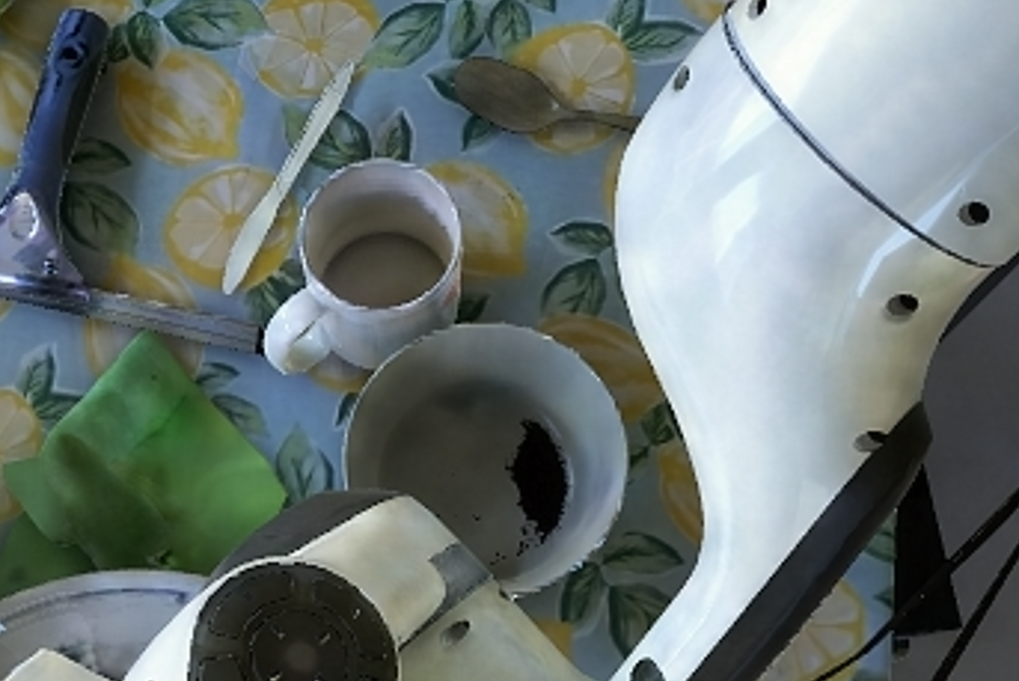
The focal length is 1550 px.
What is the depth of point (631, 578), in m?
0.842
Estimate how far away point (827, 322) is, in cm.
43.7
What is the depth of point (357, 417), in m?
0.803
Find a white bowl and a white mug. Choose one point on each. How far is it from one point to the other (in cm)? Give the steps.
White bowl: pixel (467, 420), depth ≈ 85.7 cm
White mug: pixel (360, 242), depth ≈ 87.2 cm
Gap in the image plane ≈ 11.8 cm
Depth gap = 87.2 - 85.7 = 1.5 cm
Total distance = √(gap in the image plane² + depth gap²) = √(11.8² + 1.5²) = 11.9 cm
